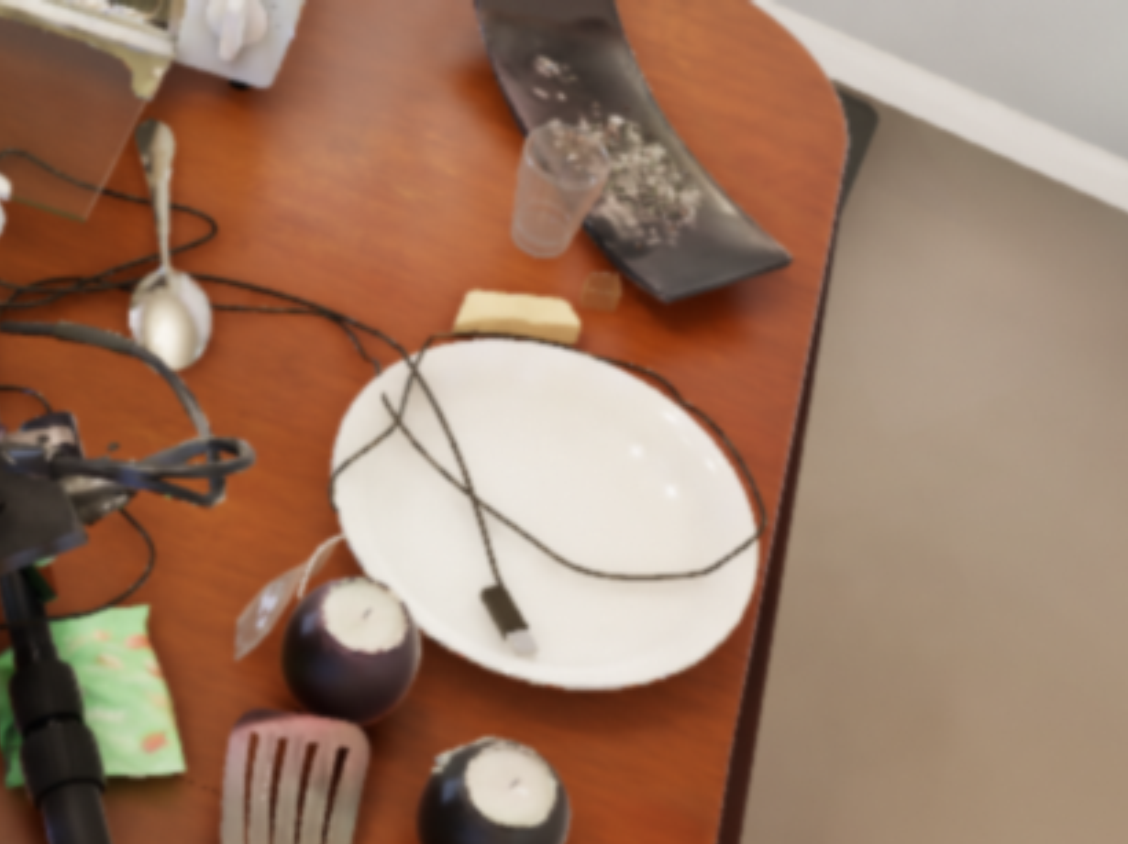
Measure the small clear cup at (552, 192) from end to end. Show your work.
Actual size ≈ 7.7 cm
Opposite edges: (528, 254), (578, 129)
Size in pixels = √((578 - 528)² + (254 - 129)²) = 135 px
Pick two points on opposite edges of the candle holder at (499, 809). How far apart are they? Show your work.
Actual size ≈ 6.5 cm
Opposite edges: (418, 803), (569, 828)
Size in pixels = √((569 - 418)² + (828 - 803)²) = 153 px
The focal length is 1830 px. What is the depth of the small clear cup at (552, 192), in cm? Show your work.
Depth = focal length · actual size / size in pixels = 1830 · 7.7 / 135 = 104.4 cm
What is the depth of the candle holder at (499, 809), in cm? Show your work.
Depth = focal length · actual size / size in pixels = 1830 · 6.5 / 153 = 77.7 cm
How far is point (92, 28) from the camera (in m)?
1.08
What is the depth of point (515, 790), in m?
0.77
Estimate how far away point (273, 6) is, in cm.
104.5
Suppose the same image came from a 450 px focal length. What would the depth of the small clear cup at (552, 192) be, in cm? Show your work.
Depth = focal length · actual size / size in pixels = 450 · 7.7 / 135 = 25.7 cm
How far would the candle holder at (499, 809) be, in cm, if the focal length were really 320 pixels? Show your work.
Depth = focal length · actual size / size in pixels = 320 · 6.5 / 153 = 13.6 cm
